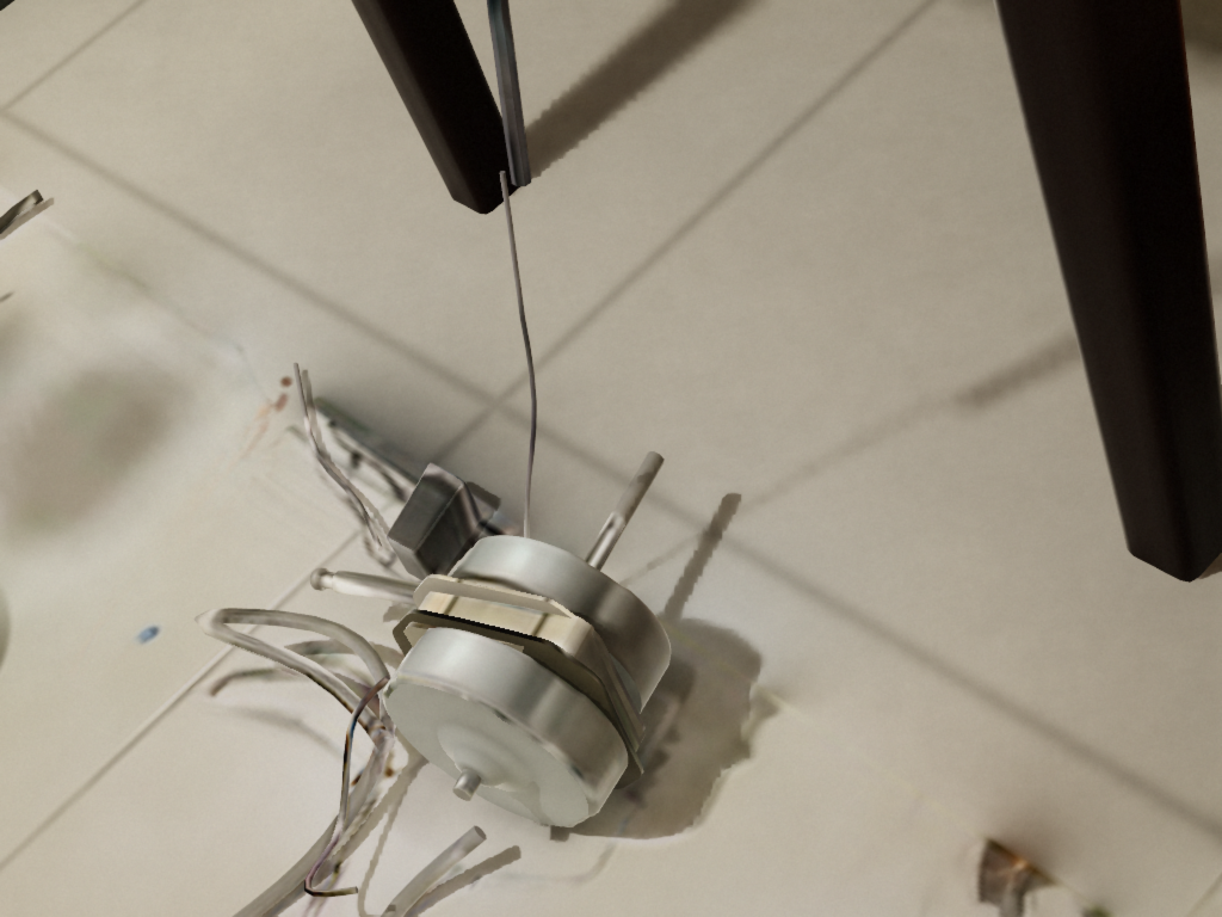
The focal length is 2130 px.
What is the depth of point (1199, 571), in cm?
79.2
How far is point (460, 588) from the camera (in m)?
0.787
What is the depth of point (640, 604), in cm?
78.6
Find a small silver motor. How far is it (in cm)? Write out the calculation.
Pixel: (559, 683)
Opposite edges: (492, 536), (590, 816)
Size in the image = sqrt((590 - 492)^2 + (816 - 536)^2) = 297 px
Physical size ≈ 11.0 cm
Depth = focal length * physical size / size in the image = 2130 * 11.0 / 297 = 78.9 cm
